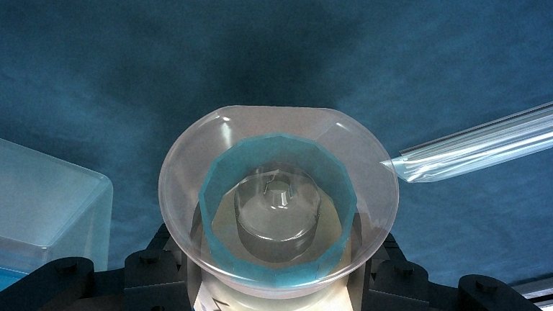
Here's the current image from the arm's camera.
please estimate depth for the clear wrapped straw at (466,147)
About 16.5 centimeters
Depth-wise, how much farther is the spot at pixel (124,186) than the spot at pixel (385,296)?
About 12.4 centimeters
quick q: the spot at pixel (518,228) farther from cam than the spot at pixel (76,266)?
Yes
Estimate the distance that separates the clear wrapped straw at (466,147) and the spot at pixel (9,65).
About 16.0 centimeters
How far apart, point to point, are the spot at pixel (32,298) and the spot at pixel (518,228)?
About 22.9 centimeters
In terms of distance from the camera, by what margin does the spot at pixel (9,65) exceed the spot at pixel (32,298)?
About 5.6 centimeters
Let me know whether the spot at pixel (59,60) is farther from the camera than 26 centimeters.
No
